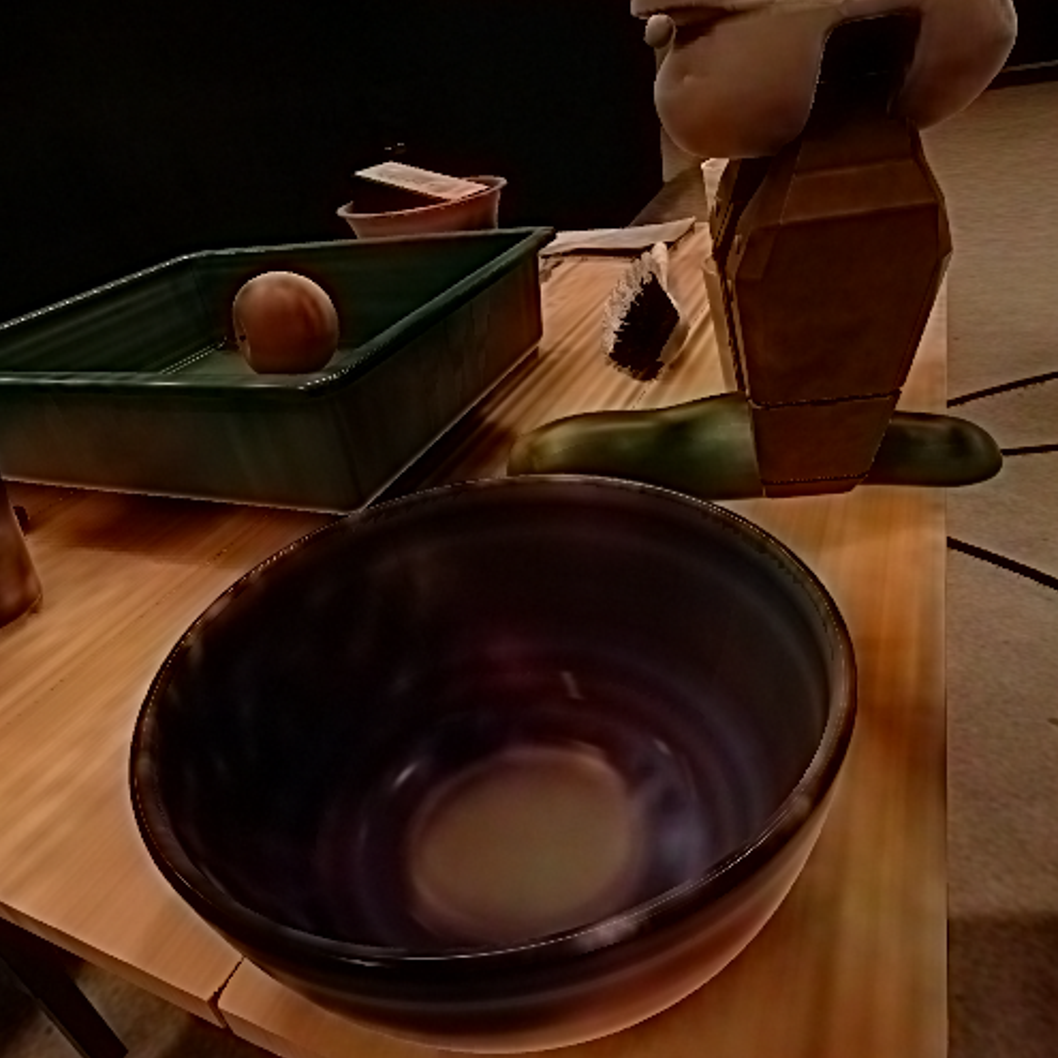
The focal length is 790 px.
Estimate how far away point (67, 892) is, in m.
0.22
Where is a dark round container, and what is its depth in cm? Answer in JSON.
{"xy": [529, 740], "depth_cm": 23.0}
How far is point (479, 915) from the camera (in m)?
0.19
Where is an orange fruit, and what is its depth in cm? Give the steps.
Pixel: (306, 338)
Edge pixels: (233, 322), (337, 322)
Size in pixels = 337 − 233 = 104 px
Actual size ≈ 7.0 cm
Distance from the camera = focal length × actual size ÷ size in pixels = 790 × 7.0 ÷ 104 = 53.2 cm
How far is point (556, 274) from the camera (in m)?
0.72
